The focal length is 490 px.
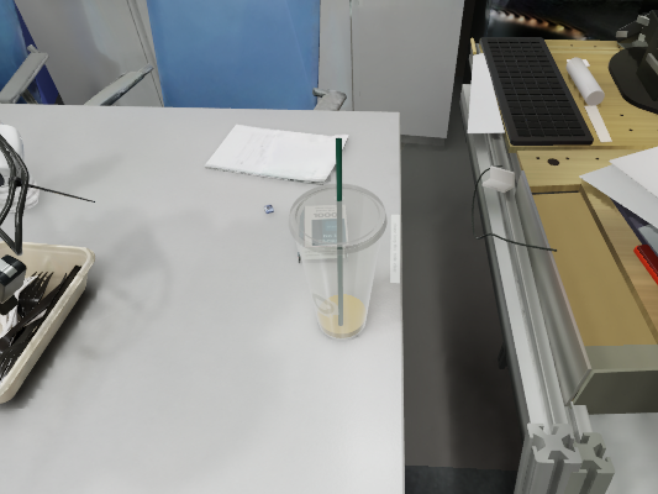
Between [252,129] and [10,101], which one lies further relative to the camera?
[10,101]

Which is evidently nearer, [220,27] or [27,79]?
[220,27]

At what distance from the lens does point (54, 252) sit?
26.14 inches

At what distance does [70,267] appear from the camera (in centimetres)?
66.9

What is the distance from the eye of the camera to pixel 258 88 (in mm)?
1195

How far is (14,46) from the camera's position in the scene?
136.6 centimetres

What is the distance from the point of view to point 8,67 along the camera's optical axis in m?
1.40

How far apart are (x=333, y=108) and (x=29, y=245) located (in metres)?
0.65

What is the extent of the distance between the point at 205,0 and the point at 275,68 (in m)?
0.22

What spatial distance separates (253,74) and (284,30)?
13.5 centimetres

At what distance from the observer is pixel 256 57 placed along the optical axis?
116.6cm

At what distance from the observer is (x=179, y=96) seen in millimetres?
1286

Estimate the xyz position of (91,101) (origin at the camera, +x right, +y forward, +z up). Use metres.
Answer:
(-0.539, 1.152, 0.331)

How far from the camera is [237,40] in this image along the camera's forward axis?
116.8cm

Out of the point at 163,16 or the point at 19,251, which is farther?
the point at 163,16

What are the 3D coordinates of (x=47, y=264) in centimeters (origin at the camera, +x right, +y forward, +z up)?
(-37.3, 67.3, -2.4)

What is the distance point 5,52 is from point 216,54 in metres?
0.63
